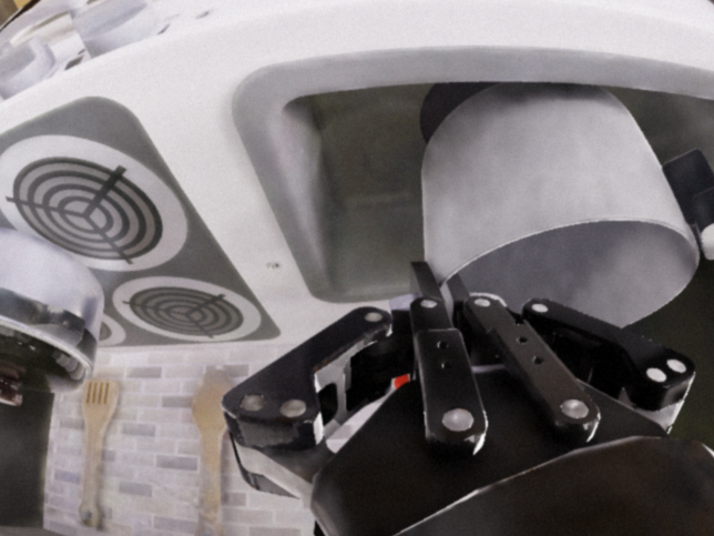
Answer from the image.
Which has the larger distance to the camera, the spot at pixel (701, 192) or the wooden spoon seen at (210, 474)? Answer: The wooden spoon seen at (210, 474)
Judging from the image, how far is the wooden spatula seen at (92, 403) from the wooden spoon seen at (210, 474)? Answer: 15.1 centimetres
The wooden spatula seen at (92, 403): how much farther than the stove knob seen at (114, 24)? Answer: 19.2 centimetres
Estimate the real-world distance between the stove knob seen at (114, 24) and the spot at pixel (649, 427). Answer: 24.0 centimetres
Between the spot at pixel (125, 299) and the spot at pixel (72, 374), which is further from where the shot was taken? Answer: The spot at pixel (125, 299)
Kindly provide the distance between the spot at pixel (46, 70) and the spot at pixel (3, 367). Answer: 16.7 centimetres
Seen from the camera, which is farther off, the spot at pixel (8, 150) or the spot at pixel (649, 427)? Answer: The spot at pixel (8, 150)
